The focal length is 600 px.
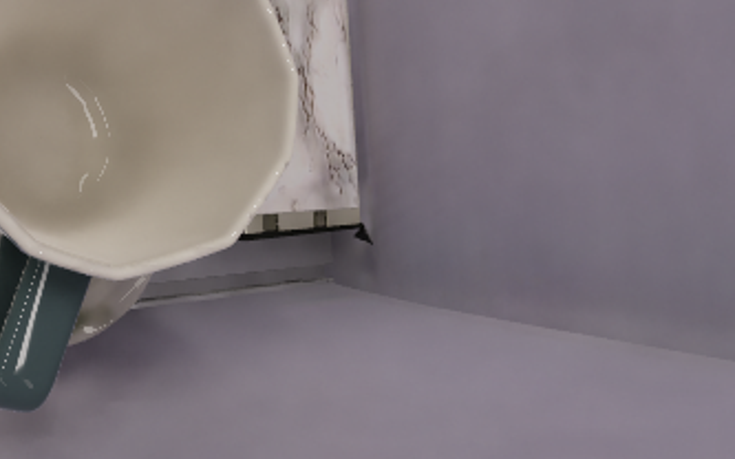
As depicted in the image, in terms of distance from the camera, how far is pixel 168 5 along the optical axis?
0.159 meters

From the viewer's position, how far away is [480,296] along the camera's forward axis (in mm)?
278

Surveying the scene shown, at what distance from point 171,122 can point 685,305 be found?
0.174m

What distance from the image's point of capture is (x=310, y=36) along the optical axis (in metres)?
0.292

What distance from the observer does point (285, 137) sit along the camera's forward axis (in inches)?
5.80

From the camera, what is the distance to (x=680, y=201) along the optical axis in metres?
0.216

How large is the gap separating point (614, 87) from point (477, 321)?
0.337 feet

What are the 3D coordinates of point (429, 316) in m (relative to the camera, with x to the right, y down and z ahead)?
(0.021, 0.037, 0.279)

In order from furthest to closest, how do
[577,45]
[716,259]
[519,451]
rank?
[577,45], [716,259], [519,451]

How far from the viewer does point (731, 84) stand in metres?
0.202

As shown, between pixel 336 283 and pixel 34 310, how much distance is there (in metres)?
0.242

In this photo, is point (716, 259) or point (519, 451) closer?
point (519, 451)

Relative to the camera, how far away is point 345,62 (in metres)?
0.306

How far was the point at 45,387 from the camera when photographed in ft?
0.399

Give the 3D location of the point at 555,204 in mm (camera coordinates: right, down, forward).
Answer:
(64, -11, 247)

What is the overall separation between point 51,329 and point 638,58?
0.650 ft

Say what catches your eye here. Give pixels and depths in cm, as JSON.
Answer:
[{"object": "mug", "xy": [109, 159], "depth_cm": 21.4}]
